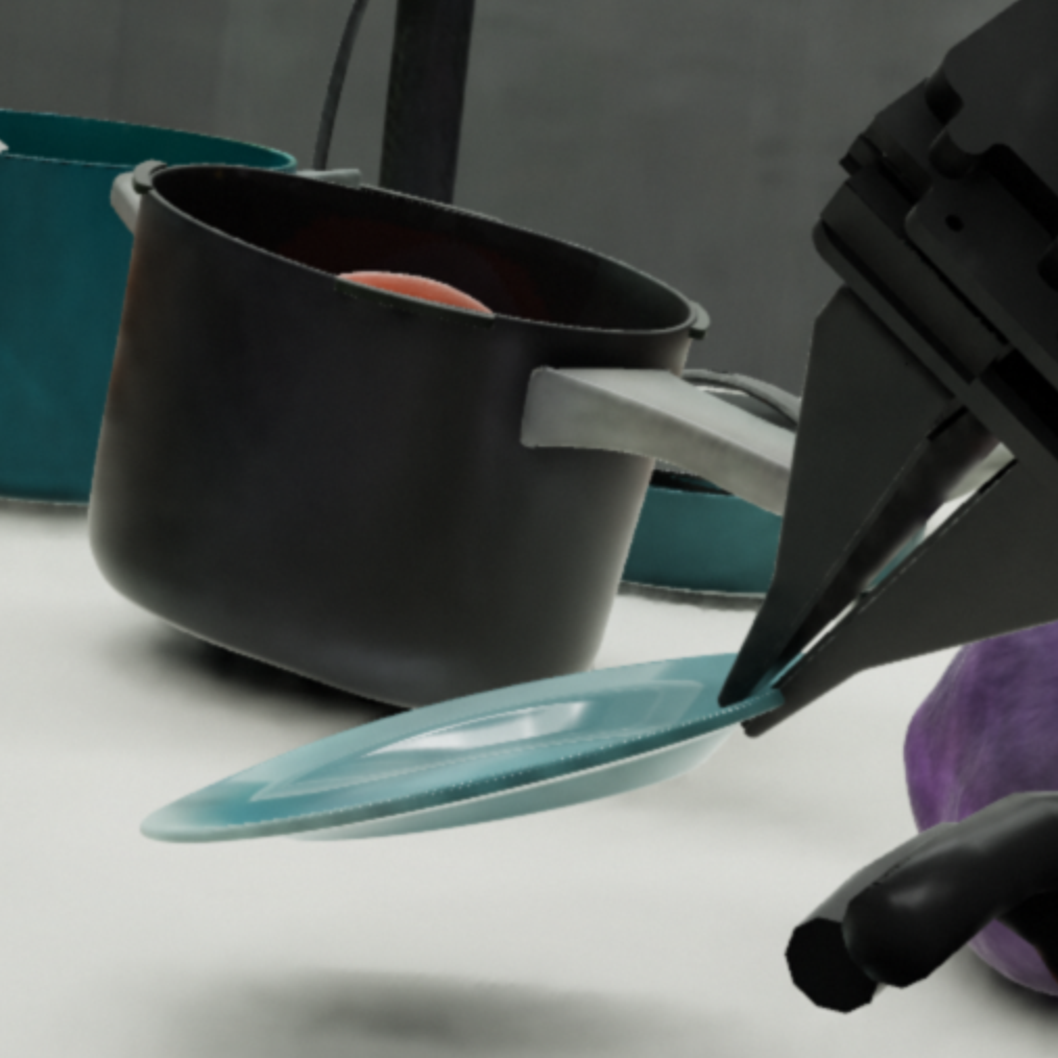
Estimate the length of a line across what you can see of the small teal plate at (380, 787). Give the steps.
Actual size ≈ 9.6 cm
Opposite edges: (139, 826), (784, 697)
Apparent size = √((784 - 139)² + (826 - 697)²) = 658 px
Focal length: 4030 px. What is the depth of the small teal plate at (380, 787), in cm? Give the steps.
Depth = focal length · actual size / apparent size = 4030 · 9.6 / 658 = 58.8 cm
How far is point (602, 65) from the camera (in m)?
1.702
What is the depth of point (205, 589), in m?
0.778
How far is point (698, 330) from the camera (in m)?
0.800
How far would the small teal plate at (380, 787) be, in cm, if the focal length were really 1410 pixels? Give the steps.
Depth = focal length · actual size / apparent size = 1410 · 9.6 / 658 = 20.6 cm
